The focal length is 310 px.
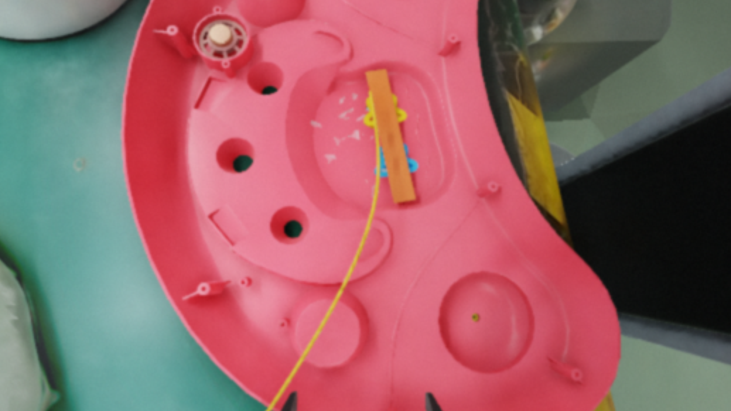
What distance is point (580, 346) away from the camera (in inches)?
6.63

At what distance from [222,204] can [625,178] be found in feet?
1.120

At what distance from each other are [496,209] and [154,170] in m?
0.191

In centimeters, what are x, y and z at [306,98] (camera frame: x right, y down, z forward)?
(-3.7, -6.5, 19.5)

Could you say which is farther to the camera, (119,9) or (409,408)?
(119,9)

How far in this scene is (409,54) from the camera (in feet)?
0.670

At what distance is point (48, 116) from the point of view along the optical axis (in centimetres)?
18.1

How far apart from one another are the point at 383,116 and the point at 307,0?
0.302 feet

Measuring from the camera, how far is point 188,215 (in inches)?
6.90

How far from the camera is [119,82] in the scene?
0.192 m

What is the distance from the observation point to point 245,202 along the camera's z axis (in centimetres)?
17.2

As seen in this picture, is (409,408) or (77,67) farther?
(77,67)

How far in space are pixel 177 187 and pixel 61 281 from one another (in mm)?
78

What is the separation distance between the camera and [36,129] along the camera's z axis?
7.04 inches

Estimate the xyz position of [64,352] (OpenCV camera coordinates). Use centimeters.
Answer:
(-15.8, 7.7, 15.6)

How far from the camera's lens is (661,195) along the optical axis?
262 millimetres

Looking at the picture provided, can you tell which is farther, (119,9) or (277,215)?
(119,9)

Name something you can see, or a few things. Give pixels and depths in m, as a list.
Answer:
- red tray (537, 334): 0.174 m
